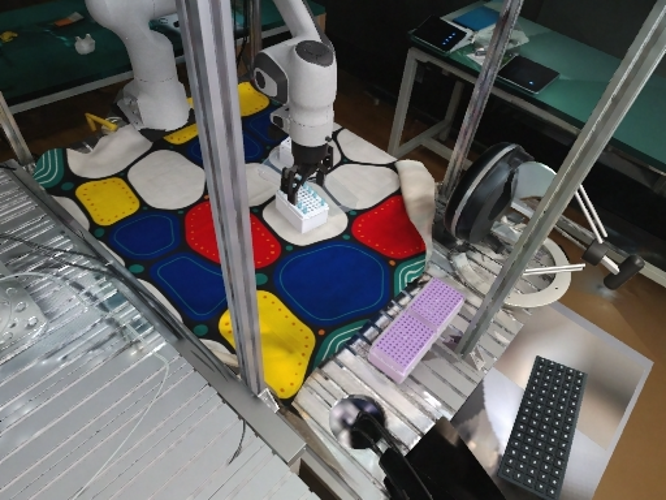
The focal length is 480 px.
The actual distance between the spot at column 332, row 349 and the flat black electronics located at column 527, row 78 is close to one hundred thirty-seven centimetres.
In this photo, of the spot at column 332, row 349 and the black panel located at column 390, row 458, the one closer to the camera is the black panel located at column 390, row 458.
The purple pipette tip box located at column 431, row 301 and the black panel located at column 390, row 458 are thirty-three centimetres apart.
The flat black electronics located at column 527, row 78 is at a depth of one hundred seventy-eight centimetres.
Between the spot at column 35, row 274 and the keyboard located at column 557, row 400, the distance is one hundred four centimetres.
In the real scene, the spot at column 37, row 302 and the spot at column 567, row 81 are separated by one hundred eighty-nine centimetres, point to point.
